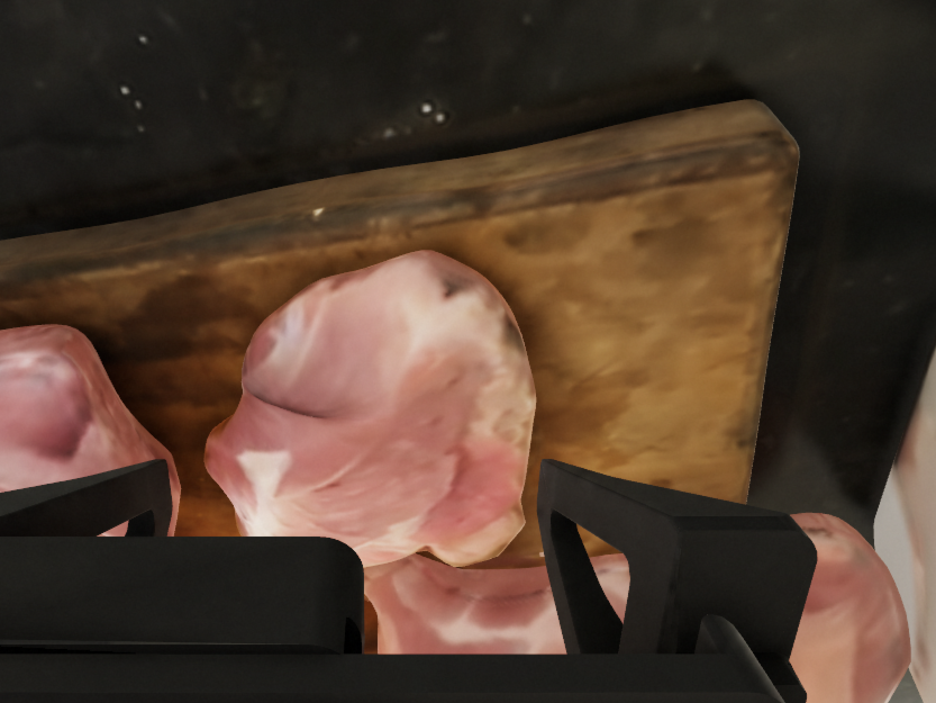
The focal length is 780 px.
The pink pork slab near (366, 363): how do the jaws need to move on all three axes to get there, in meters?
right by 0.003 m, up by 0.019 m, forward by 0.032 m
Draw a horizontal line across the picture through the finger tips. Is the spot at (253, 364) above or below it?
above
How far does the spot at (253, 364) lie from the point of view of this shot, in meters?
0.223 m
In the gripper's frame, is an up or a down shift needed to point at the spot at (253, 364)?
up
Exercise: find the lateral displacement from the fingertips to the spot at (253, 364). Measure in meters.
left by 0.030 m
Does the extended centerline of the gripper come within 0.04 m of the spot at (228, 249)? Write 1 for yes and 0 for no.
0
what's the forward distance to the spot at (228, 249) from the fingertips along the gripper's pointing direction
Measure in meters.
0.057 m
